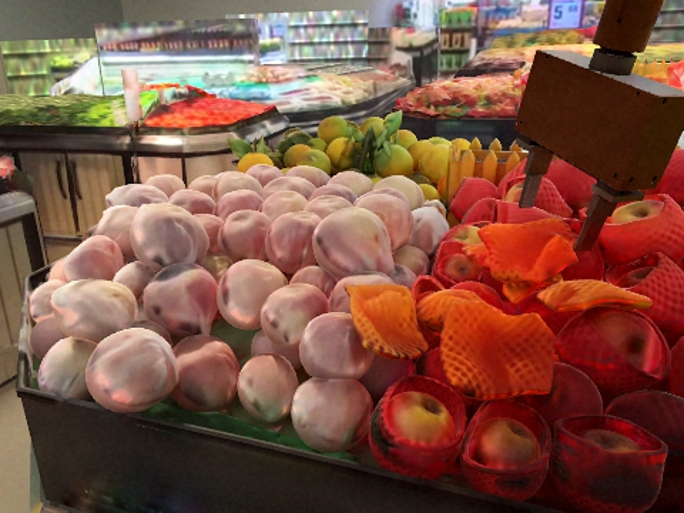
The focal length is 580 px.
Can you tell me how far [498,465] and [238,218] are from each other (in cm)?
48.2

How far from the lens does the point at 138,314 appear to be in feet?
2.419

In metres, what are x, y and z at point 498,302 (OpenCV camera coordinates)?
(0.179, 0.053, 0.680)

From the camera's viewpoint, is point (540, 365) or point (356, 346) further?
point (356, 346)

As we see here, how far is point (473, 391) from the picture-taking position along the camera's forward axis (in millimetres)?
512

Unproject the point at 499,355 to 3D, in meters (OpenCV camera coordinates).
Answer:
(0.146, 0.093, 0.551)

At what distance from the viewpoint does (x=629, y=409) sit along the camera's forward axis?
0.529 meters

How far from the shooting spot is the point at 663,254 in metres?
0.621

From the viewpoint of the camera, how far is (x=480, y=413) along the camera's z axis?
52.3cm

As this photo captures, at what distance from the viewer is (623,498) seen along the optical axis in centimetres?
46.8

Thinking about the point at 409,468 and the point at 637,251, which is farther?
the point at 637,251

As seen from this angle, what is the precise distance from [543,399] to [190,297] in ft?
1.345

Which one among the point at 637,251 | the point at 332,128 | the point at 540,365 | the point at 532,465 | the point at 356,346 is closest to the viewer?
the point at 532,465

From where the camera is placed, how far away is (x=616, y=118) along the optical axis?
510mm

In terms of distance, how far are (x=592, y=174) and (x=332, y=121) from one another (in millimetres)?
971

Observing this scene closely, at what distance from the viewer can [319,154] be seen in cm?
130.6

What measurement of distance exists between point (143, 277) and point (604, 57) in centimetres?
57.8

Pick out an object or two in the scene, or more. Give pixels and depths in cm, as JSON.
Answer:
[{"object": "pale apple", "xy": [344, 250], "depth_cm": 70.6}, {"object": "orange foam net", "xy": [508, 244], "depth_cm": 62.4}]
